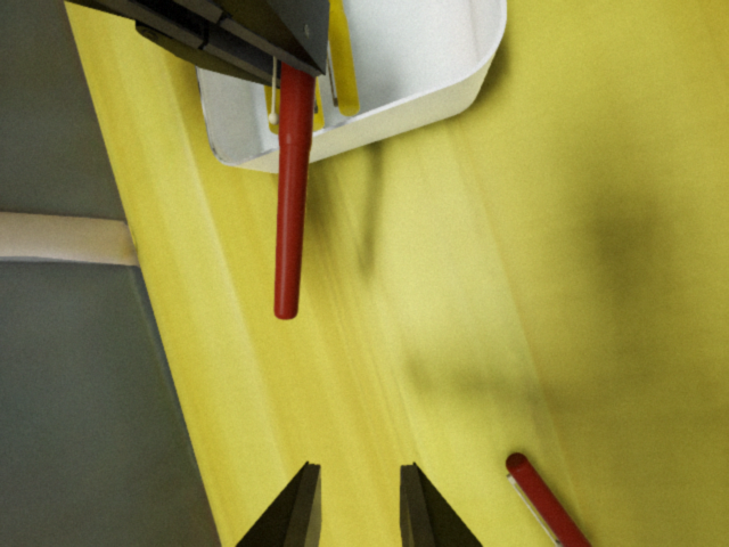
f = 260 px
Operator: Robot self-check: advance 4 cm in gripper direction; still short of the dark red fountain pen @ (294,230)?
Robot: no
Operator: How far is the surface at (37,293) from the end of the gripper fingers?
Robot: approx. 33.7 cm
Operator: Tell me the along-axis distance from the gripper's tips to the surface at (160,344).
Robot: approx. 21.0 cm
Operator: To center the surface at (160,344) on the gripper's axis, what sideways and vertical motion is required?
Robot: left: 24.3 cm, down: 2.0 cm
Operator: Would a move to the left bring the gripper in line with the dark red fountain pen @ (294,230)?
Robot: yes
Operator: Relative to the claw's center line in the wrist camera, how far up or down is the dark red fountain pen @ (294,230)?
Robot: up: 10.5 cm
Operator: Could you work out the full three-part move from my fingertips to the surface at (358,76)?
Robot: left: 0.3 cm, up: 21.5 cm, forward: 10.3 cm
